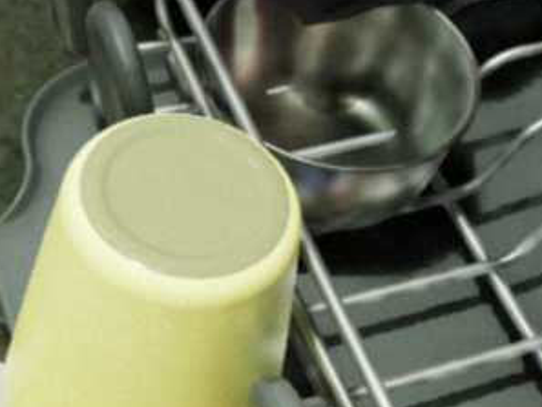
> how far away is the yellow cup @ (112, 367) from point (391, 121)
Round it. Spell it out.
nineteen centimetres
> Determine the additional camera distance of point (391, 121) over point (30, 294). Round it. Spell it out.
thirteen centimetres
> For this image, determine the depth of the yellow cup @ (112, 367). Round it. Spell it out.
twenty-nine centimetres
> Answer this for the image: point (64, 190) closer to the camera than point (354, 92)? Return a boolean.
true
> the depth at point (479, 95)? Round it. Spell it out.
thirty-nine centimetres
